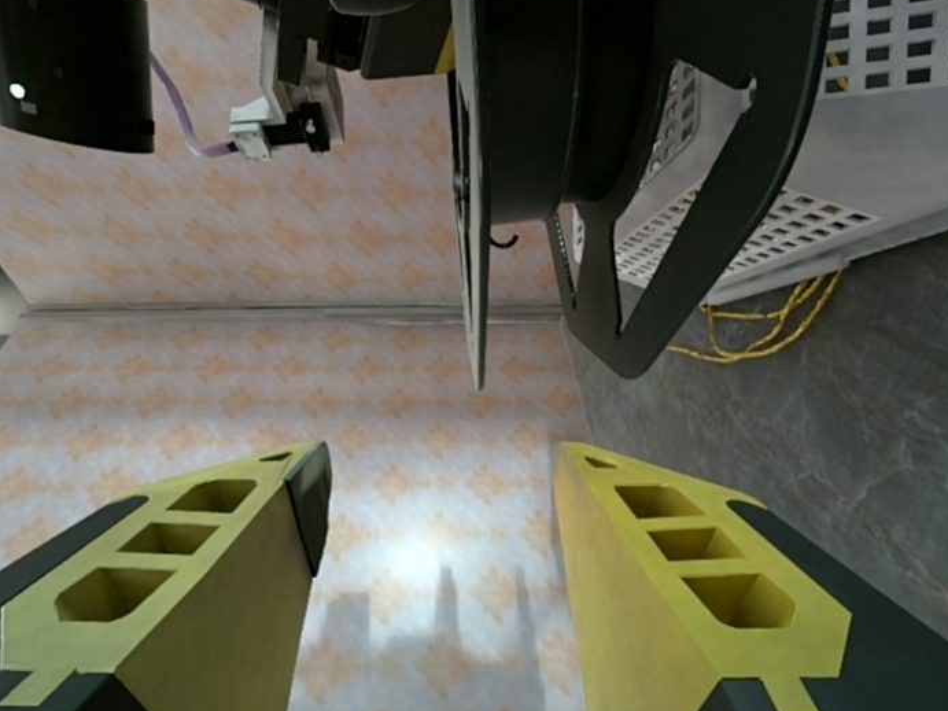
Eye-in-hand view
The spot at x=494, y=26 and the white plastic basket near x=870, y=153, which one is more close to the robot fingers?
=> The spot at x=494, y=26
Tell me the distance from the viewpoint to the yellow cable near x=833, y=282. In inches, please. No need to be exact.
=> 10 in
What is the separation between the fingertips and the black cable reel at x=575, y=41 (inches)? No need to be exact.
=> 5 in
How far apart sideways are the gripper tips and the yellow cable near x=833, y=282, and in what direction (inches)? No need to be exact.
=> Right 8 in
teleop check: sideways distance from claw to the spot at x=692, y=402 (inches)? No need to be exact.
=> Right 8 in
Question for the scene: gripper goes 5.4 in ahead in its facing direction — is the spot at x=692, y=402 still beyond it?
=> Yes
